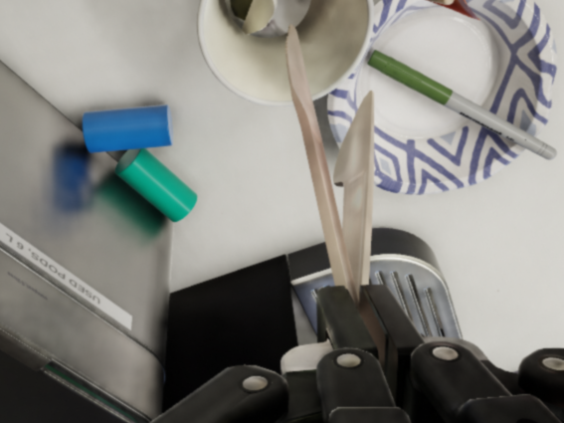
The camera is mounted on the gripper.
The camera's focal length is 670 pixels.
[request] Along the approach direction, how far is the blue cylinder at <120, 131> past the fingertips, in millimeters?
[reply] 321mm
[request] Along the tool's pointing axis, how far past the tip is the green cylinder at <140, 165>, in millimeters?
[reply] 332mm
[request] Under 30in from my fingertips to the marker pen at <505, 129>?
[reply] yes
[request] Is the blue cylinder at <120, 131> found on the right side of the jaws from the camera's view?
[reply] no
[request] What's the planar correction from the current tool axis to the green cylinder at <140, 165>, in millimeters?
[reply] left: 87mm, down: 27mm
